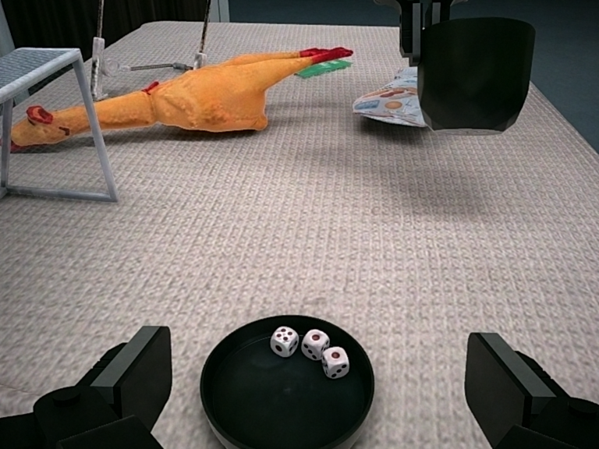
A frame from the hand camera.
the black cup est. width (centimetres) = 7.2
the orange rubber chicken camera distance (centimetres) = 47.3
